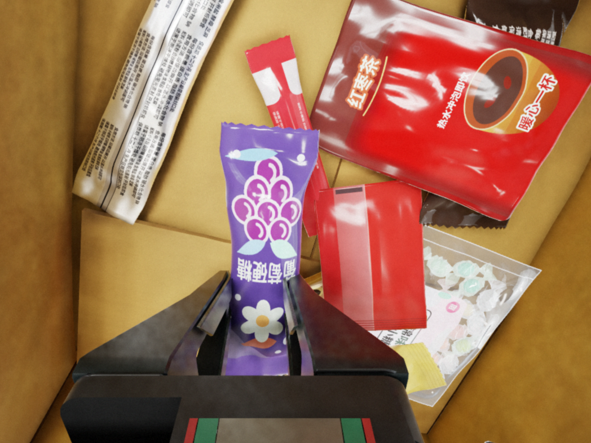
viewer distance to the red drink sachet @ column 427, row 89: 15.7 cm
distance from the red drink sachet @ column 427, row 89 to the spot at pixel column 110, row 45: 14.3 cm
distance from the red flat packet @ column 367, row 279 to the spot at pixel column 328, row 367: 11.7 cm
